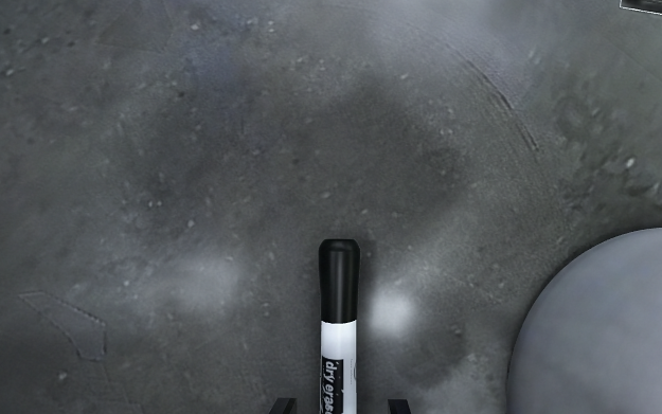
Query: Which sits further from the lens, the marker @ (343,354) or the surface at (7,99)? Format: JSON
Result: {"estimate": "surface at (7,99)"}
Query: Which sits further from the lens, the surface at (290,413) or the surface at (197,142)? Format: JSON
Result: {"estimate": "surface at (197,142)"}
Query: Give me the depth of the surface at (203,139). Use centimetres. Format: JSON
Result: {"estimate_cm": 14.1}
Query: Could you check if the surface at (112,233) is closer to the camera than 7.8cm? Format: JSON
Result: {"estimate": false}
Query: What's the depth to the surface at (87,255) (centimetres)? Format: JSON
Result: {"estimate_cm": 13.8}
